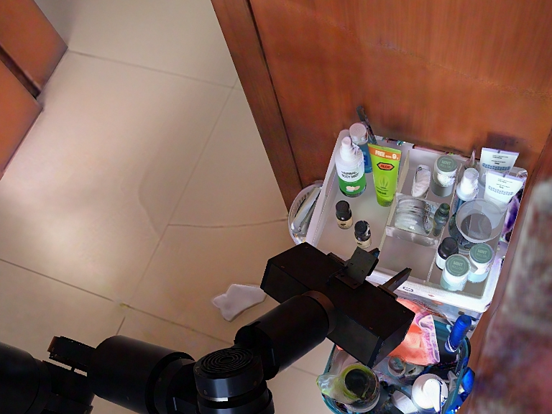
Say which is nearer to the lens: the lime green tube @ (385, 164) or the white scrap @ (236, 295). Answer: The lime green tube.
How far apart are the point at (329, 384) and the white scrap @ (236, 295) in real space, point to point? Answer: 427 millimetres.
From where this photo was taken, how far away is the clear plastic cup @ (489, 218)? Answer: 806 millimetres.
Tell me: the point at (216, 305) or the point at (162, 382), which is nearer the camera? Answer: The point at (162, 382).
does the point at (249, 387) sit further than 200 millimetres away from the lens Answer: Yes.
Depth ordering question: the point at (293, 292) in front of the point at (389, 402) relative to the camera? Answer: Yes.
